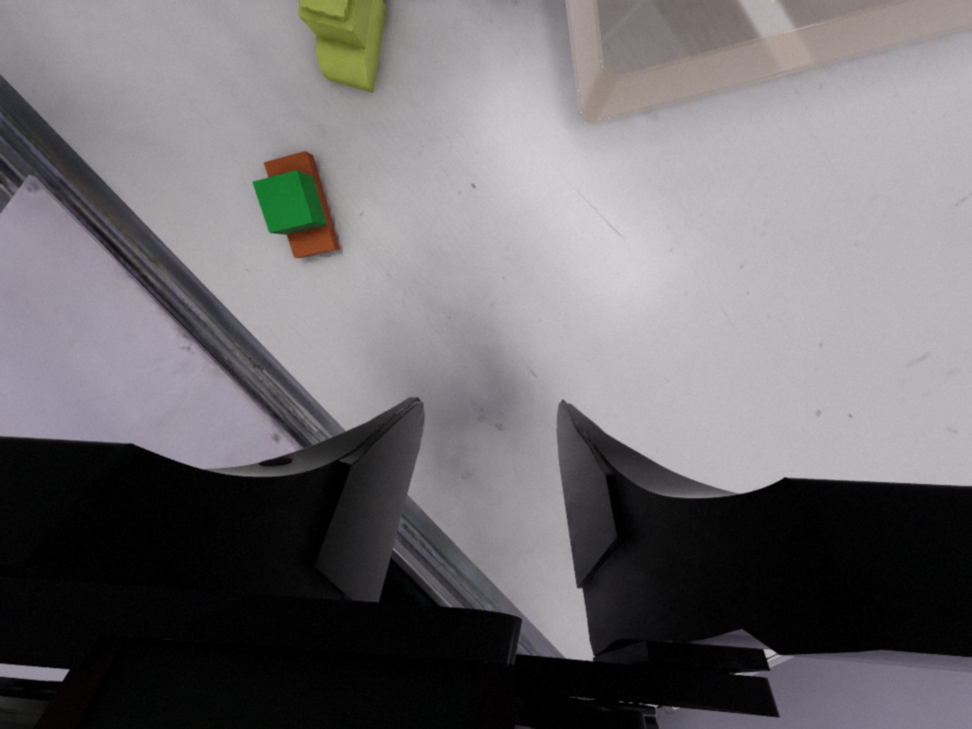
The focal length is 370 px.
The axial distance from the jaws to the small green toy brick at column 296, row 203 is 142 millimeters.
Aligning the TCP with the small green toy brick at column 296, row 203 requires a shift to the left.
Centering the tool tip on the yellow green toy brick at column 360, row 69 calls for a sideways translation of 93 millimeters to the left.
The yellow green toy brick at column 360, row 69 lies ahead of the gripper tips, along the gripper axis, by 201 millimeters.
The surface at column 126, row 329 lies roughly 344 millimeters from the fingertips.
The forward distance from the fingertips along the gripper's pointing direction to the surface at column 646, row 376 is 98 millimeters.
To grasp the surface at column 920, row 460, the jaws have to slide right.
